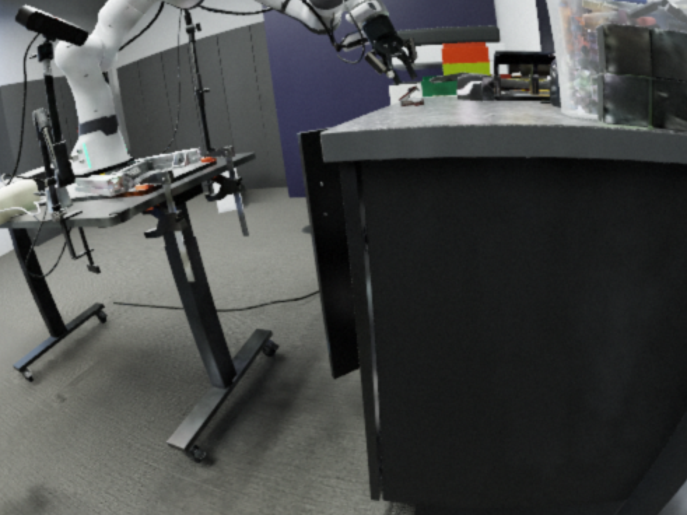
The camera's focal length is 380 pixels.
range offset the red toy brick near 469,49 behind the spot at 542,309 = 82.9 cm
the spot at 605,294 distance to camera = 42.4 cm
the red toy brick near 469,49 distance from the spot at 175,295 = 186.1 cm
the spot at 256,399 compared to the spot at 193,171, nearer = The spot at 193,171
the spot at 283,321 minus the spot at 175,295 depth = -29.6 cm
